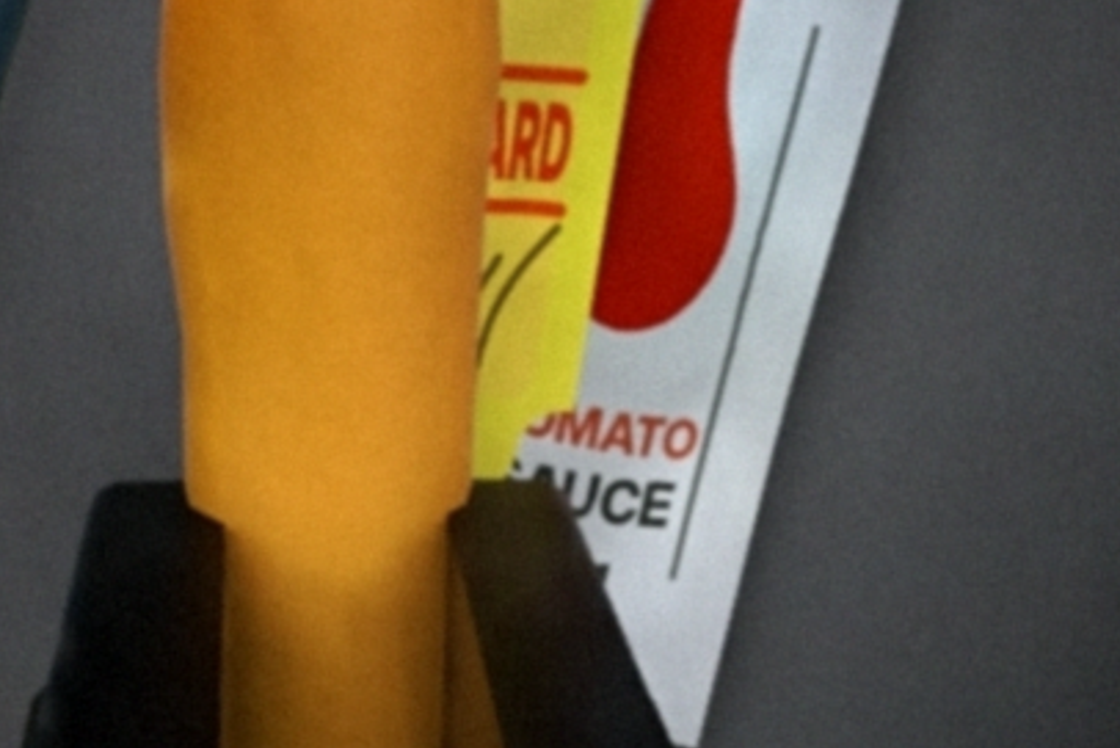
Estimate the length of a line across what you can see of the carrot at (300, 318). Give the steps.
Actual size ≈ 1.4 cm
Edge pixels: (179, 318), (480, 318)
Apparent size = 480 - 179 = 301 px
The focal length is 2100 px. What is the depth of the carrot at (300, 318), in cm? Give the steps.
Depth = focal length · actual size / apparent size = 2100 · 1.4 / 301 = 9.8 cm
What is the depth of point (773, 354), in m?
0.178
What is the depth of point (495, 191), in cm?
17.1
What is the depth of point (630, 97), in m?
0.170
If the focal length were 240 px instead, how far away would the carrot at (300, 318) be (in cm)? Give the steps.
Depth = focal length · actual size / apparent size = 240 · 1.4 / 301 = 1.1 cm
